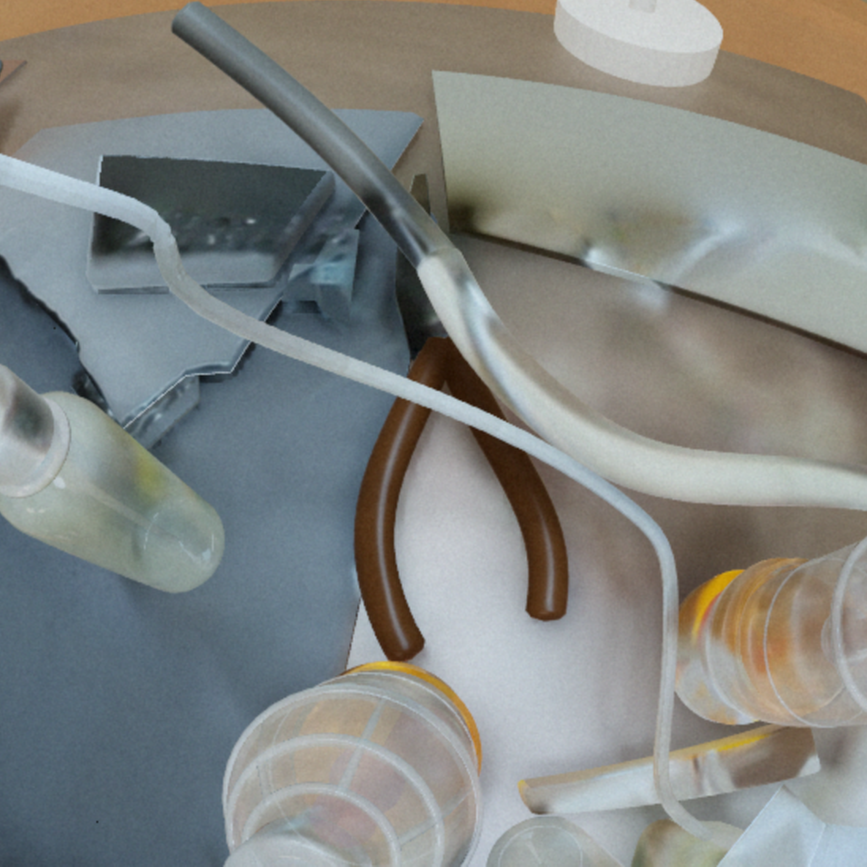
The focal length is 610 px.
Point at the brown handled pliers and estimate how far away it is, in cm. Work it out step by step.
Position in the image: (394, 442)
Edge pixels: (387, 657), (394, 400)
Span in the image = sqrt((394 - 387)^2 + (657 - 400)^2) = 257 px
True span ≈ 7.9 cm
Depth = focal length * true span / span in the image = 610 * 7.9 / 257 = 18.8 cm
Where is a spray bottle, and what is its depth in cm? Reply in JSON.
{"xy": [90, 481], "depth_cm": 10.9}
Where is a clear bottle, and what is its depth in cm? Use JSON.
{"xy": [768, 658], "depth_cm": 10.9}
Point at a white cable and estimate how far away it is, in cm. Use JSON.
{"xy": [7, 171], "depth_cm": 6.1}
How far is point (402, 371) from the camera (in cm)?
20.8
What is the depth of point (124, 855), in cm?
14.3
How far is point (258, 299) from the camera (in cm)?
21.7
